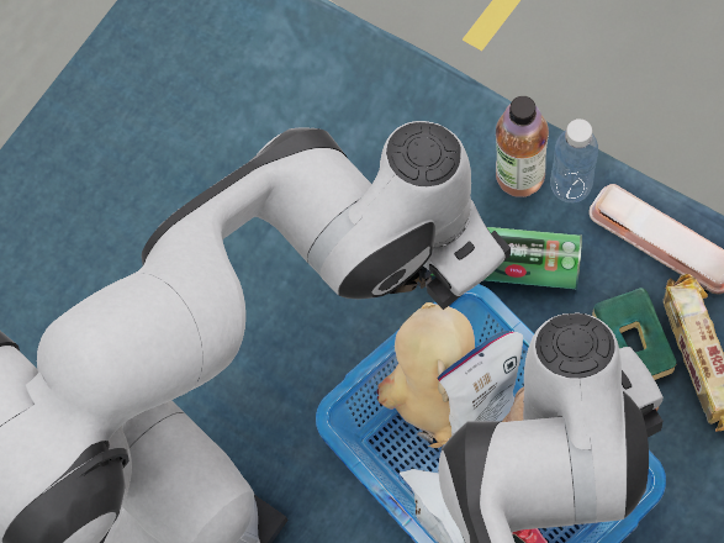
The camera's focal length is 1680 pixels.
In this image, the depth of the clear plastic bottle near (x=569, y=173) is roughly 2.0 m.
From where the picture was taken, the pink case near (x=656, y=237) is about 2.1 m away.
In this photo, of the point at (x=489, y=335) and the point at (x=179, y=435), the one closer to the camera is the point at (x=179, y=435).
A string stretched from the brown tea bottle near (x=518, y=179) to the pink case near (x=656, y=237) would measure 0.2 m.
